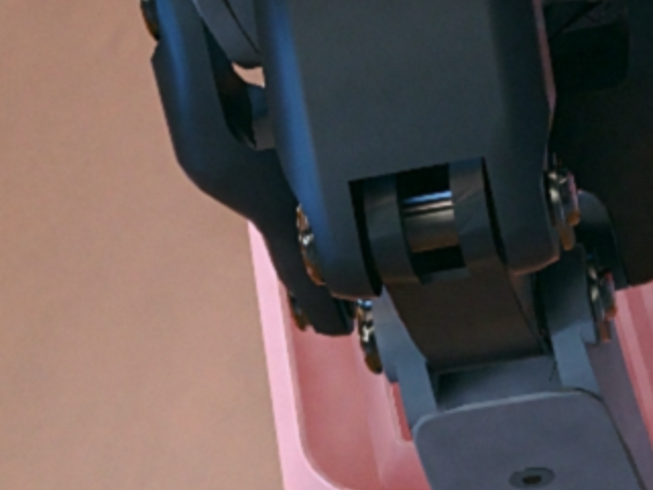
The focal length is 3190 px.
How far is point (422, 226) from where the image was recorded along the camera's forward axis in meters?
0.275

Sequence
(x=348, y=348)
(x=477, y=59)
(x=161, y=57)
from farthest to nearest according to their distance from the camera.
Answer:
(x=348, y=348)
(x=161, y=57)
(x=477, y=59)

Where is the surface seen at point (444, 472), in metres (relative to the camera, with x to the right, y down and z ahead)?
(0.011, 0.022, 0.310)

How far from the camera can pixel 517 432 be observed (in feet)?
0.994

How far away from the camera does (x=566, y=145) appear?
11.50 inches

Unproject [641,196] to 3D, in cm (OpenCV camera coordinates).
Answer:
(2.9, -0.5, 29.6)

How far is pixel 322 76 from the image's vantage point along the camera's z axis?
0.271 metres

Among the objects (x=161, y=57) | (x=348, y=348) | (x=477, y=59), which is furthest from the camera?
(x=348, y=348)

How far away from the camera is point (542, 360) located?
0.989 ft

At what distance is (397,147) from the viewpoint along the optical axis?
271 mm

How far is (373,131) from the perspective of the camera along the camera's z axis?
0.271m

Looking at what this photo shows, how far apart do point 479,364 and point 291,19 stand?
4.3 cm

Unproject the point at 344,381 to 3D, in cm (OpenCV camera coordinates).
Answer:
(0.2, 1.5, 35.8)

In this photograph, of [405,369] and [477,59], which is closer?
[477,59]

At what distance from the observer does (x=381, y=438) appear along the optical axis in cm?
34.7

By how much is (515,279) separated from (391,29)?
2.7 centimetres

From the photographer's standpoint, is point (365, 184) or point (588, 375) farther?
point (588, 375)

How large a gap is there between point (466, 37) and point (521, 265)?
0.067 ft

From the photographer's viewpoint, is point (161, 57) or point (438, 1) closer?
point (438, 1)

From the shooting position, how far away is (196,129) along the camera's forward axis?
294 millimetres

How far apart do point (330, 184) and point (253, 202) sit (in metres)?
0.026
